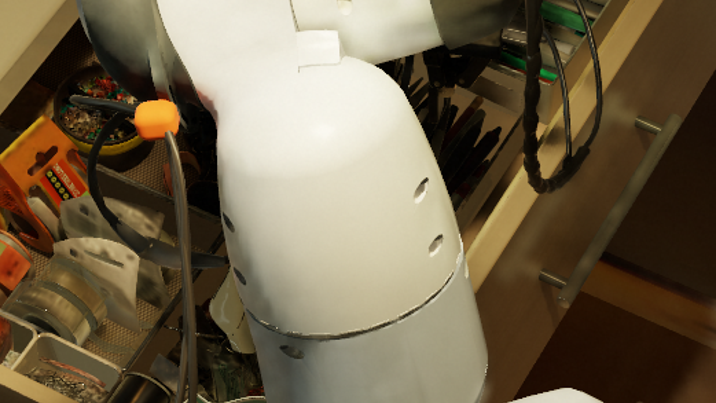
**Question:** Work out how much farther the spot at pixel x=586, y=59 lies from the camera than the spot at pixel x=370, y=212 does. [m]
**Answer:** 0.93m

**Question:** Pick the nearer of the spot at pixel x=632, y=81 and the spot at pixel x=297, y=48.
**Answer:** the spot at pixel x=297, y=48

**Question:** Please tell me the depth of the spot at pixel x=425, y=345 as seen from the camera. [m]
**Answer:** 1.21m

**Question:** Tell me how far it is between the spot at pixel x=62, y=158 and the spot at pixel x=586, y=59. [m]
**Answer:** 0.44m

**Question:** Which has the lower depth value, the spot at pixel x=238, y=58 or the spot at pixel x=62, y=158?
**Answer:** the spot at pixel x=238, y=58

